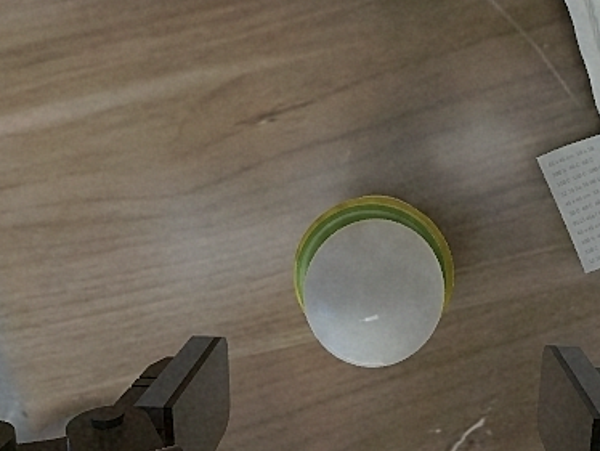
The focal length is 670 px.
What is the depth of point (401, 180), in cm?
25.6
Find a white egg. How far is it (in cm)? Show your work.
Location: (379, 291)
Endpoints: (322, 344), (424, 241)
Apparent size = √((424 - 322)² + (344 - 241)²) = 145 px
True size ≈ 4.4 cm
Distance from the camera = focal length × true size / apparent size = 670 × 4.4 / 145 = 20.3 cm
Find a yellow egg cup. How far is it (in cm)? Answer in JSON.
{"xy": [406, 209], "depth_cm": 22.1}
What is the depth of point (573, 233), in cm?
25.6
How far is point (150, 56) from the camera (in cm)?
24.6
